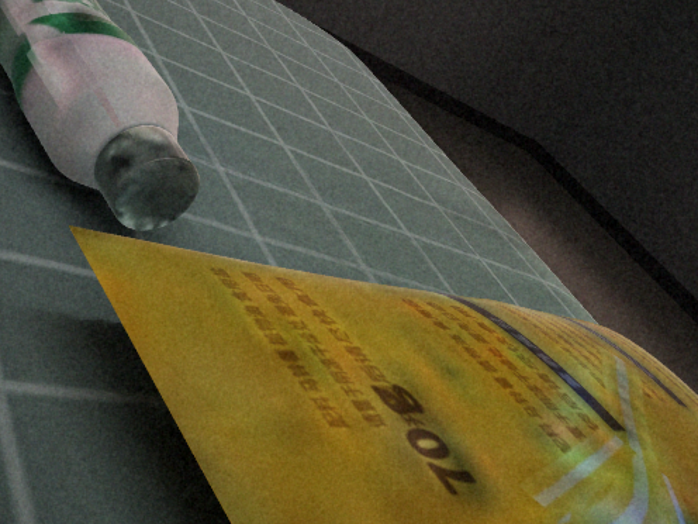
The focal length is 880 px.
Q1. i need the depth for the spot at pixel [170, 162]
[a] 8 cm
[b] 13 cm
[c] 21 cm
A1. [c]

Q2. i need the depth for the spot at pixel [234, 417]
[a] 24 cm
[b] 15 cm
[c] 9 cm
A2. [b]

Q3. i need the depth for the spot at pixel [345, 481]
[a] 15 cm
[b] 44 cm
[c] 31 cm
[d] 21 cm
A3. [a]

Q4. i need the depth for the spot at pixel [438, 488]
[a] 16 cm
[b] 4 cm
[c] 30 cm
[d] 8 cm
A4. [a]

